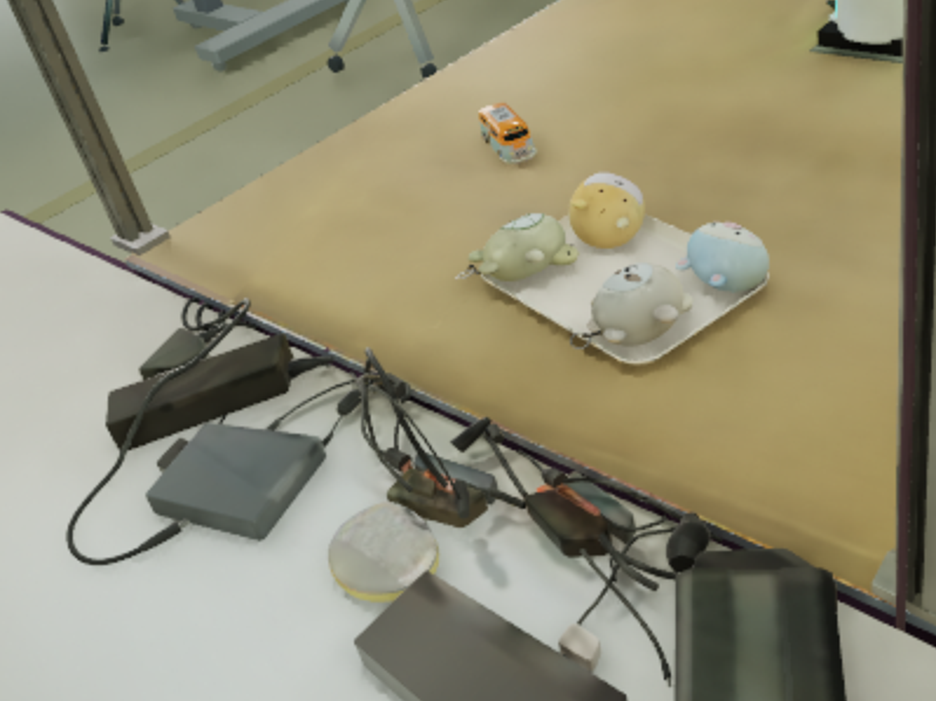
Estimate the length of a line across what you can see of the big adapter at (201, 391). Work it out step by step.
Physical span ≈ 17.4 cm
Edges: (143, 413), (292, 358)
Span in the image = √((292 - 143)² + (413 - 358)²) = 159 px
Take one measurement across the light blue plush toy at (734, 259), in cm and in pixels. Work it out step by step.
Physical span ≈ 9.9 cm
Edges: (689, 237), (764, 275)
Span in the image = √((764 - 689)² + (275 - 237)²) = 84 px
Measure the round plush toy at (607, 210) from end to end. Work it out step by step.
Physical span ≈ 9.2 cm
Edges: (579, 238), (633, 185)
Span in the image = √((633 - 579)² + (238 - 185)²) = 76 px
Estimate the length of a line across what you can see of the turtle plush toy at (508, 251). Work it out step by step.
Physical span ≈ 11.6 cm
Edges: (473, 262), (564, 234)
Span in the image = √((564 - 473)² + (262 - 234)²) = 95 px
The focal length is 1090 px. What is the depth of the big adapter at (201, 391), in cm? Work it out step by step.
Distance = focal length × physical span / span in the image = 1090 × 17.4 / 159 = 119.3 cm
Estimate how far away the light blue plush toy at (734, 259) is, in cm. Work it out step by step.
Distance = focal length × physical span / span in the image = 1090 × 9.9 / 84 = 128.5 cm
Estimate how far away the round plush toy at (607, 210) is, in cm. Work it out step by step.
Distance = focal length × physical span / span in the image = 1090 × 9.2 / 76 = 131.9 cm
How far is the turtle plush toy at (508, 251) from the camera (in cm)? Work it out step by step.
Distance = focal length × physical span / span in the image = 1090 × 11.6 / 95 = 133.1 cm
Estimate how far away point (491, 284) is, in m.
1.349
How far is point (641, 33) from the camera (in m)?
1.922
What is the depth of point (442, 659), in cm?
87.3
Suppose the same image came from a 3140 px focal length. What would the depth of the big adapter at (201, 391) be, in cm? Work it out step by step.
Distance = focal length × physical span / span in the image = 3140 × 17.4 / 159 = 343.6 cm
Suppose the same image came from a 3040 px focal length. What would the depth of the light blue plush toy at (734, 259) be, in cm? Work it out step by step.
Distance = focal length × physical span / span in the image = 3040 × 9.9 / 84 = 358.3 cm
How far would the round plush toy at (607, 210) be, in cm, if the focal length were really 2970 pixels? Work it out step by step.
Distance = focal length × physical span / span in the image = 2970 × 9.2 / 76 = 359.5 cm
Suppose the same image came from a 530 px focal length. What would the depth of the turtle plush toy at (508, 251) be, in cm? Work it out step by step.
Distance = focal length × physical span / span in the image = 530 × 11.6 / 95 = 64.7 cm
